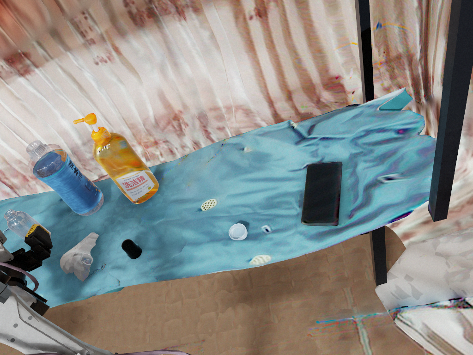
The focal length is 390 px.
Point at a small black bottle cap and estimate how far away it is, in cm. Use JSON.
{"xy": [131, 247], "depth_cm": 87.8}
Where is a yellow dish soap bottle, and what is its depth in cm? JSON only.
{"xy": [117, 148], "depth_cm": 87.2}
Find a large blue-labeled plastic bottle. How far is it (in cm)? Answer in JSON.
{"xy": [63, 182], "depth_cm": 93.3}
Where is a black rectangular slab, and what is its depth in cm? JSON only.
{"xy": [320, 186], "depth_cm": 86.3}
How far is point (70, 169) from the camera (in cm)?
93.7
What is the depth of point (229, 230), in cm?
86.0
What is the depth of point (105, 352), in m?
0.57
